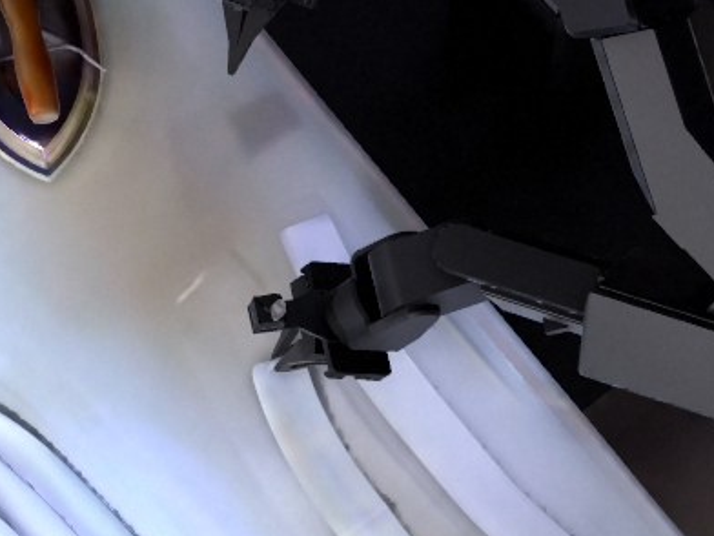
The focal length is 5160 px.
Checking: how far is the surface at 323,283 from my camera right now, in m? 4.36 m
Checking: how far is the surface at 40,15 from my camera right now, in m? 4.51 m
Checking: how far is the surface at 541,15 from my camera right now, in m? 4.75 m
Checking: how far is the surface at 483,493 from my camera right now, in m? 4.41 m
